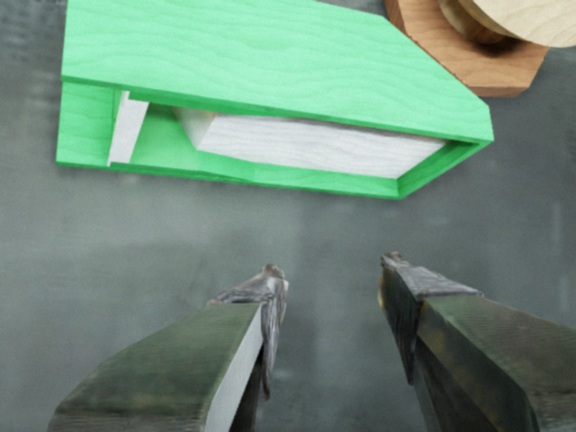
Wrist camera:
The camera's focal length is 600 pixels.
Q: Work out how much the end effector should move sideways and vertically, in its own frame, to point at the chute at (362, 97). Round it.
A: Go 1 centimeter to the right and 3 centimeters up.
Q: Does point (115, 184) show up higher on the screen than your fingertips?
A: Yes.
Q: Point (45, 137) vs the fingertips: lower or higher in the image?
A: Point (45, 137) is higher in the image.
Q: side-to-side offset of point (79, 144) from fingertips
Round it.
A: 8 centimeters to the left.
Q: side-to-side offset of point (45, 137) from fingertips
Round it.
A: 9 centimeters to the left.
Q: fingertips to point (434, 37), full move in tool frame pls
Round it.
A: The TCP reaches point (434, 37) after a tool-frame translation of 5 centimeters to the right, 2 centimeters up and 15 centimeters forward.
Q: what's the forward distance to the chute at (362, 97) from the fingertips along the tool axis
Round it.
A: ~5 centimeters.
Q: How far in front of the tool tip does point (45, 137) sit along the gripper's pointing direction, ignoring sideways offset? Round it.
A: ~7 centimeters.
